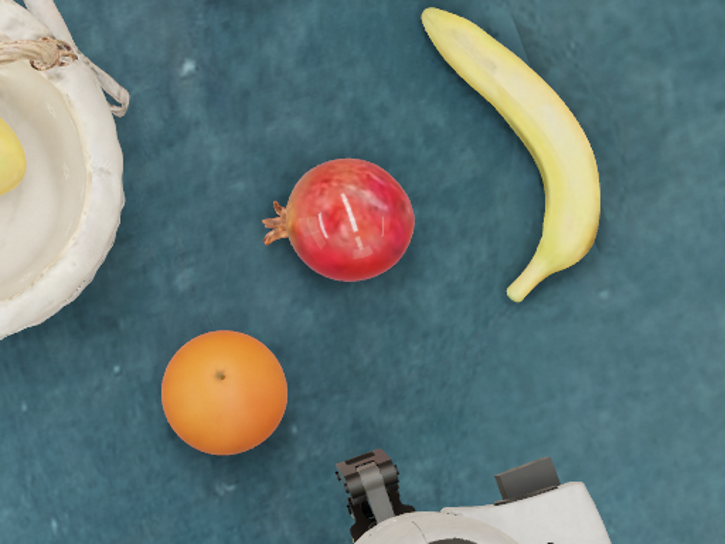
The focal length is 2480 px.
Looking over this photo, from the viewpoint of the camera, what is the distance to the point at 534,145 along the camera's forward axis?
1598 millimetres

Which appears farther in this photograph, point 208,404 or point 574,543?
point 208,404

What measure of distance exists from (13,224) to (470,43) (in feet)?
1.036

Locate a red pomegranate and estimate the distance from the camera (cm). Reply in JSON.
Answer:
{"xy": [364, 235], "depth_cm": 153.8}

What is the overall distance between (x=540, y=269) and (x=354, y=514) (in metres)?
0.407

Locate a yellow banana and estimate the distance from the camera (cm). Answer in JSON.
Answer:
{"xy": [520, 94], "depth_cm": 159.0}

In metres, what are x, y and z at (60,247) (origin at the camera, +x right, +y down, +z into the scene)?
(-0.188, -0.015, 1.538)

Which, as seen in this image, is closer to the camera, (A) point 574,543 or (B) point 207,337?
(A) point 574,543

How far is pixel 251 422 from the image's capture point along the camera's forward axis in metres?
1.528

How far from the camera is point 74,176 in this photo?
5.103ft

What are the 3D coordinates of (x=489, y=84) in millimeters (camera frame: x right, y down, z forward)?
(82, -121, 1595)

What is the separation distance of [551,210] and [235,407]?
247 mm

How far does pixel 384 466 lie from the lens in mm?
1188

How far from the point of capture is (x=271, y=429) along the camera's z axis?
60.84 inches

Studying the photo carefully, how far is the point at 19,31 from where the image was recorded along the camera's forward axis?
4.899 ft

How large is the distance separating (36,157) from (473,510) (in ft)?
1.935

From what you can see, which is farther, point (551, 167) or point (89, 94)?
point (551, 167)

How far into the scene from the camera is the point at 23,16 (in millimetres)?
1493

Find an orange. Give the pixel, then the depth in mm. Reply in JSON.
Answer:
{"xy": [244, 404], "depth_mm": 1523}

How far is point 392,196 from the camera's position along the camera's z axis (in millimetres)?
1551
